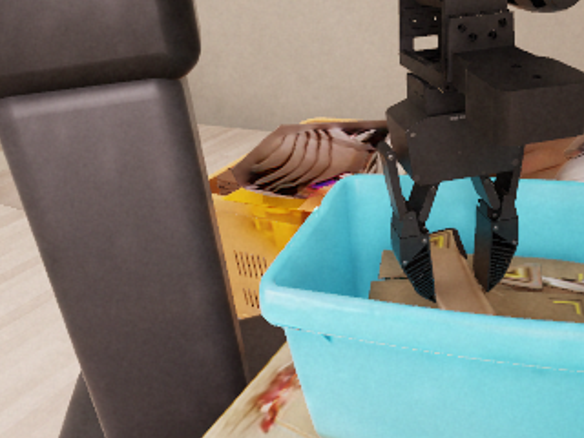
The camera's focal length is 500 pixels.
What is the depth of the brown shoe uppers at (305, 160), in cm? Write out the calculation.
Actual size ≈ 30.1 cm
Edges: (235, 164), (370, 157)
Apparent size = √((370 − 235)² + (164 − 157)²) = 135 px
Distance = focal length × actual size / apparent size = 500 × 30.1 / 135 = 111.5 cm
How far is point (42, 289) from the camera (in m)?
1.65
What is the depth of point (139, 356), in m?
0.58
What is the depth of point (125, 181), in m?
0.52
